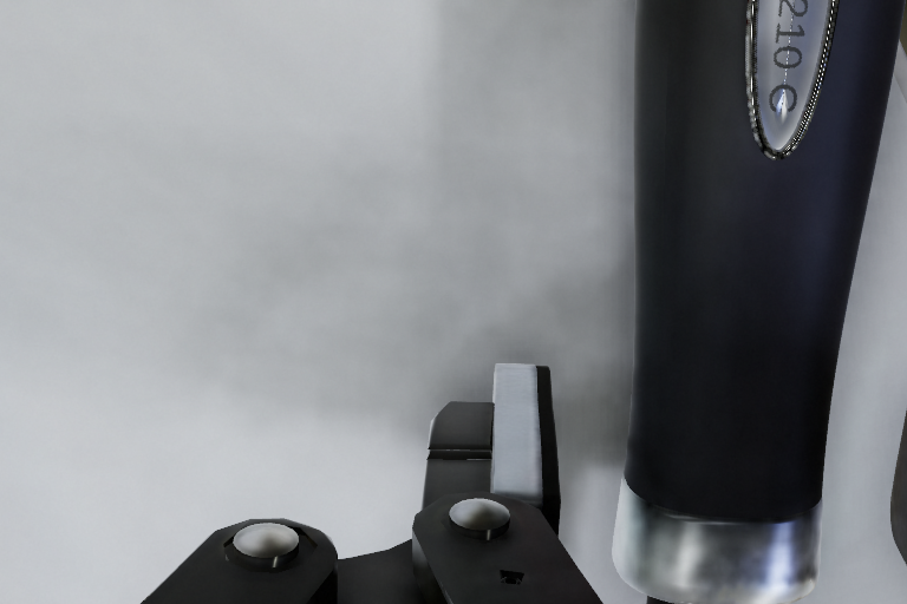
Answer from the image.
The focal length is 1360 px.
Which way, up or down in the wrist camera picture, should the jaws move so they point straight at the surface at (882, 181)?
up
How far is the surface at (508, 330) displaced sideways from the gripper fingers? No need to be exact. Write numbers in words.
left by one inch
